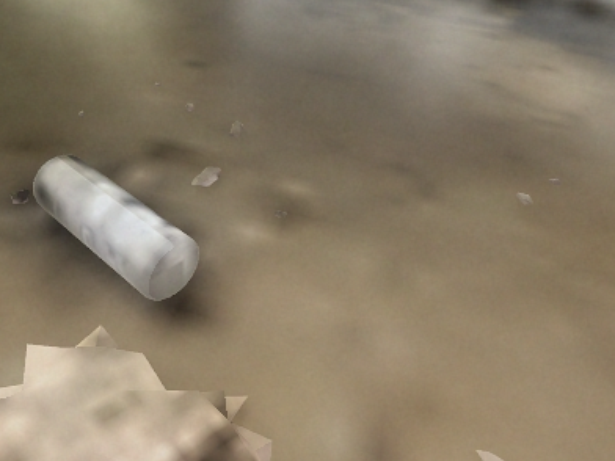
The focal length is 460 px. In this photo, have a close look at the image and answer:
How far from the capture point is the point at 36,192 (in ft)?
0.26

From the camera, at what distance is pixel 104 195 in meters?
0.07

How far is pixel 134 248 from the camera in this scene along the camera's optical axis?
2.69 inches

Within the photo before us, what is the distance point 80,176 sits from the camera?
7.7 cm

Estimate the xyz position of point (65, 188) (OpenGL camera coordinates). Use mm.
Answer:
(-42, 7, -76)

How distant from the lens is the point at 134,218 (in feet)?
0.23

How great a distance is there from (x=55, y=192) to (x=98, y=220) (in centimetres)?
1.2

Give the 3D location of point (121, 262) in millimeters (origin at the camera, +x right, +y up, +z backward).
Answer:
(-29, -5, -69)

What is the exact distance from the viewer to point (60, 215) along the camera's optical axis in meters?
0.08

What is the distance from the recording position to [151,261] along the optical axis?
0.07 m

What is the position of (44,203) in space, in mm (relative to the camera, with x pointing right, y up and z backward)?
(-47, 5, -78)

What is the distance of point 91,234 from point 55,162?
0.059 feet

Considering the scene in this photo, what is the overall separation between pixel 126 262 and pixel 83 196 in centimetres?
1.5

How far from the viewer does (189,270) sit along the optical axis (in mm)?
75

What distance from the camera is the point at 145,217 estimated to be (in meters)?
0.07

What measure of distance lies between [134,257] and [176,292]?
1.1 centimetres
